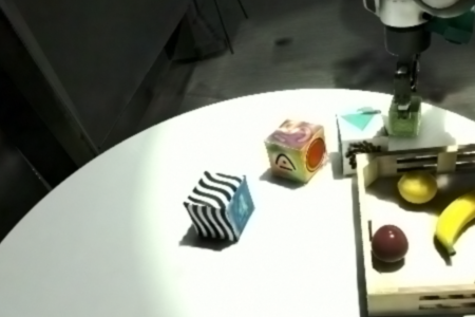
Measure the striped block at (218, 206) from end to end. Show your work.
Physical span ≈ 10.6 cm
Edge pixels: (213, 237), (224, 174)
Span in the image = sqrt((224 - 213)^2 + (237 - 174)^2) = 64 px
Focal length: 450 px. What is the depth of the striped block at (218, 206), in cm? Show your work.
Distance from the camera = focal length * physical span / span in the image = 450 * 10.6 / 64 = 74.5 cm
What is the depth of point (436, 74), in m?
2.346
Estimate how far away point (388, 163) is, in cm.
75.9
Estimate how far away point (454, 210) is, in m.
0.654
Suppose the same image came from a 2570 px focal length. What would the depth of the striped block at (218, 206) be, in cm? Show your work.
Distance from the camera = focal length * physical span / span in the image = 2570 * 10.6 / 64 = 425.7 cm
